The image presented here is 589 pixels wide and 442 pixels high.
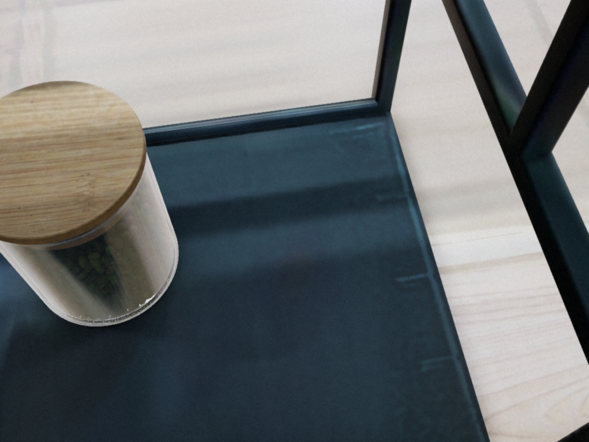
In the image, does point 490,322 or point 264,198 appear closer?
point 490,322

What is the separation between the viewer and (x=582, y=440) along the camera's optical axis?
0.16 metres

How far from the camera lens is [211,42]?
0.39m

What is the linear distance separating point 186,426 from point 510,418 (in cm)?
13.6

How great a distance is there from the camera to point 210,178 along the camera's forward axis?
324 millimetres

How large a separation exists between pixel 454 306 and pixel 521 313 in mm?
31

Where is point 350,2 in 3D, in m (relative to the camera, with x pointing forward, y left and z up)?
(0.403, -0.035, 0.136)

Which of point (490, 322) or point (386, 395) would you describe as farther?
point (490, 322)

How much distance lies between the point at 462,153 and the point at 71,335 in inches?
8.44

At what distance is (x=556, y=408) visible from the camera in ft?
0.91

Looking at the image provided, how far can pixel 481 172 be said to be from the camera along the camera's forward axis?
1.108ft

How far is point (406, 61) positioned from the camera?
1.238 feet

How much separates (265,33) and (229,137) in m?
0.09

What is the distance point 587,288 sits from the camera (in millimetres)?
154

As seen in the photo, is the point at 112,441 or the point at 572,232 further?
the point at 112,441

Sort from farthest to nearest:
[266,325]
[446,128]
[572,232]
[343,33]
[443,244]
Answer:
1. [343,33]
2. [446,128]
3. [443,244]
4. [266,325]
5. [572,232]

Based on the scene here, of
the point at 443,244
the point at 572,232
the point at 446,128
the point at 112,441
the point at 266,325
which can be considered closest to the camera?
the point at 572,232

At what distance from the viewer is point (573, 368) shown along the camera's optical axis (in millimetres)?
285

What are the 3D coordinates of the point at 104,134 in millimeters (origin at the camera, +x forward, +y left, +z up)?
(231, 68, 31)

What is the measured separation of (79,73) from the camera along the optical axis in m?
0.38

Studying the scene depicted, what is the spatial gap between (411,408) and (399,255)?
7.0 cm

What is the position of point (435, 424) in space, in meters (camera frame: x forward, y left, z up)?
(0.261, -0.057, -0.082)

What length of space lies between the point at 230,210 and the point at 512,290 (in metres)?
0.14
